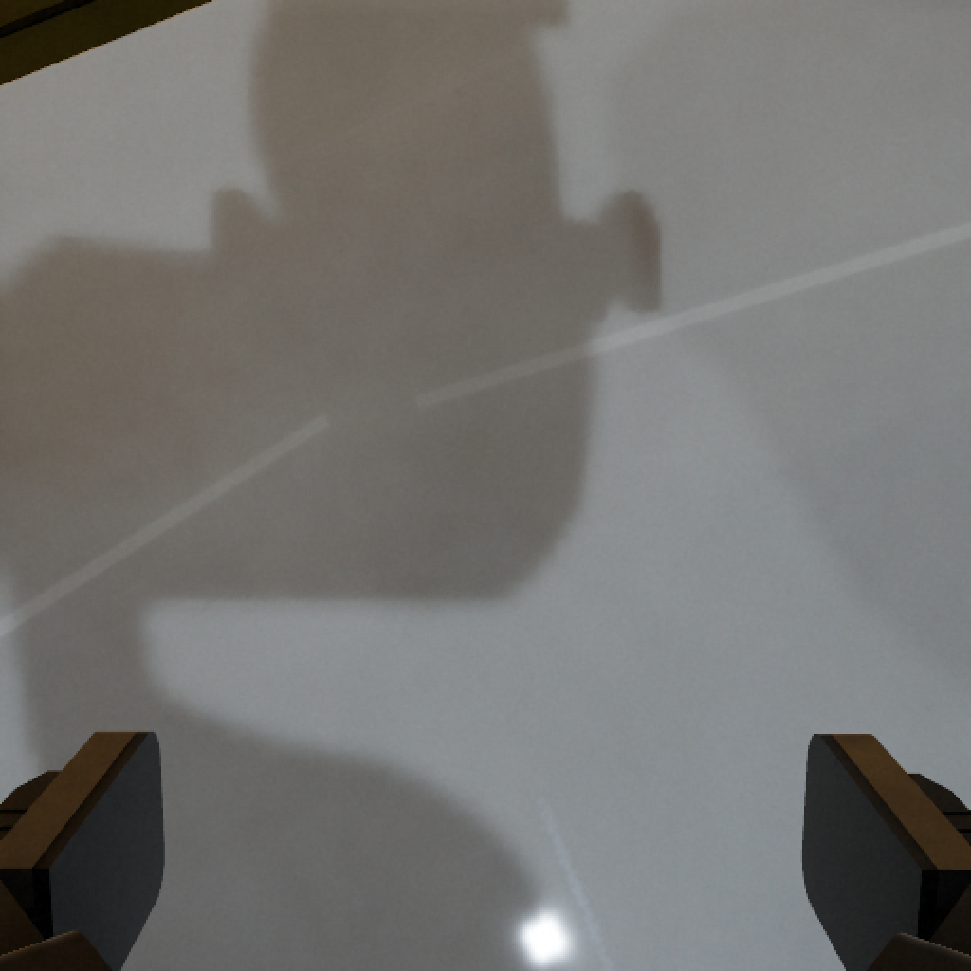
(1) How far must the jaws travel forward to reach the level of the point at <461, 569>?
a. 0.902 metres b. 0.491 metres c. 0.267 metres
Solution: c. 0.267 metres
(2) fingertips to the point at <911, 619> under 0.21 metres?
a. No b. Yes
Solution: a. No
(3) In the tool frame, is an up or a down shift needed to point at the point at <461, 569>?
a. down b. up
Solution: a. down
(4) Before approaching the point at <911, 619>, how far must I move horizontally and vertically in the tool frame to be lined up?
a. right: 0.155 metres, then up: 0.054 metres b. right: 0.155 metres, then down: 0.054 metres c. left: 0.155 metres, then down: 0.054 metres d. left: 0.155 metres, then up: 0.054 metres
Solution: b. right: 0.155 metres, then down: 0.054 metres
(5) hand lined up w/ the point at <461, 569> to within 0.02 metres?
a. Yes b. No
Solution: b. No
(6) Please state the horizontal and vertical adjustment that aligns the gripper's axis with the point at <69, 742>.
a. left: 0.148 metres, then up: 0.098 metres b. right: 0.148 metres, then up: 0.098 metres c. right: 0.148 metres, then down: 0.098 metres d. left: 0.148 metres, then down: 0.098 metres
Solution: d. left: 0.148 metres, then down: 0.098 metres
